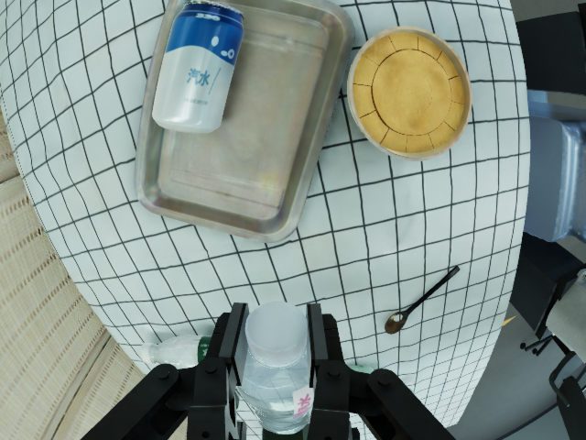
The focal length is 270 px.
- Depth estimate for the bowl at (439, 41), please. Measure in m.
- About 0.174 metres.
- Please identify which of the surface at (176, 377) and the surface at (190, 93) is nearest the camera.
- The surface at (176, 377).
- What's the depth to the surface at (540, 96) in m?
- About 0.599 metres.
- Distance of the surface at (52, 393) from the lens in m?
- About 0.327 metres.
- Given the surface at (291, 148) and the surface at (72, 348), return the one closer to the camera.
- The surface at (291, 148).
- Estimate depth: the surface at (212, 192). Measure in m.
- About 0.280 metres.
